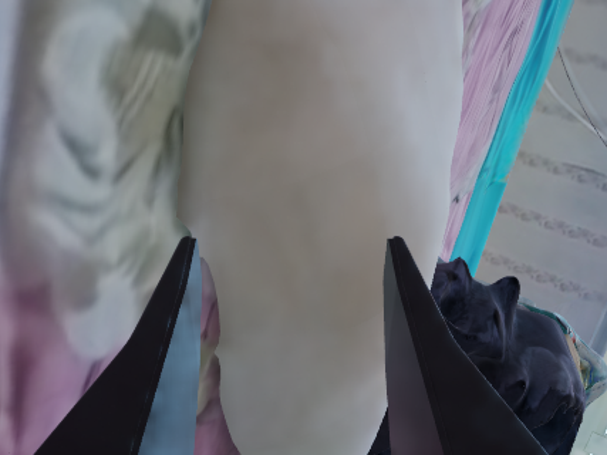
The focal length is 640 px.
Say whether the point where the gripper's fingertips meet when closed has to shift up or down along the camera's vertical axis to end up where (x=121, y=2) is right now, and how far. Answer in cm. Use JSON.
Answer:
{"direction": "up", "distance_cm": 6.3}

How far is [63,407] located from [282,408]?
0.119 m

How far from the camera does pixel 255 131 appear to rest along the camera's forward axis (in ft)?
0.668

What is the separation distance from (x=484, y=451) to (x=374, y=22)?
174 mm

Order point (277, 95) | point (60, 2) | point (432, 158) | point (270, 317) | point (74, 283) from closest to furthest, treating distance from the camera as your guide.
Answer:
point (60, 2)
point (74, 283)
point (277, 95)
point (270, 317)
point (432, 158)

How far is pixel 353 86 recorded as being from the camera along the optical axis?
8.50 inches

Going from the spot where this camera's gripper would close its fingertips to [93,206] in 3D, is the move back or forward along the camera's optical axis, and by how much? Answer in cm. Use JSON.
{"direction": "forward", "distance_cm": 5.1}

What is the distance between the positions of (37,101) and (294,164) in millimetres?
89

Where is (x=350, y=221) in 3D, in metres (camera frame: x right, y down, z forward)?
(0.018, -0.002, 0.241)

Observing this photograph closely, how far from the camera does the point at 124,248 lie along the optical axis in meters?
0.193

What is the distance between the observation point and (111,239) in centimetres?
18.8

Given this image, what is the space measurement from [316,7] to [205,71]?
0.042 metres

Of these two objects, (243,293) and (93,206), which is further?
(243,293)

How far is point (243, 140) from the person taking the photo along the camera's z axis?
20.4 centimetres

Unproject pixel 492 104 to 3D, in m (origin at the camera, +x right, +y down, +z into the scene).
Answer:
(0.214, -0.139, 0.726)

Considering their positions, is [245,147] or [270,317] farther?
[270,317]

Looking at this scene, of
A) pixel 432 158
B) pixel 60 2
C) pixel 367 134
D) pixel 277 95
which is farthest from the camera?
pixel 432 158

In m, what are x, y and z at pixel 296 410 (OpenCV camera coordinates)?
(-0.003, 0.081, 0.284)

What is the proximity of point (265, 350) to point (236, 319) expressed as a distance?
1.8 centimetres

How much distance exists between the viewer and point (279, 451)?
30.4 centimetres

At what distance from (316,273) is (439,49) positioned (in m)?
0.113

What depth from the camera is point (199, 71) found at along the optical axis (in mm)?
192

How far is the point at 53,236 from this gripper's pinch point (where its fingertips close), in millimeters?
77

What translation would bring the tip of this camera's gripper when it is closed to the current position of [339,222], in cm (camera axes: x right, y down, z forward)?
(1.5, -0.8, 11.0)

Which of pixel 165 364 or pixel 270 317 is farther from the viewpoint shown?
pixel 270 317

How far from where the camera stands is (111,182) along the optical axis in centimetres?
18.5

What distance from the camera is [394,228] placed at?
25.6 centimetres
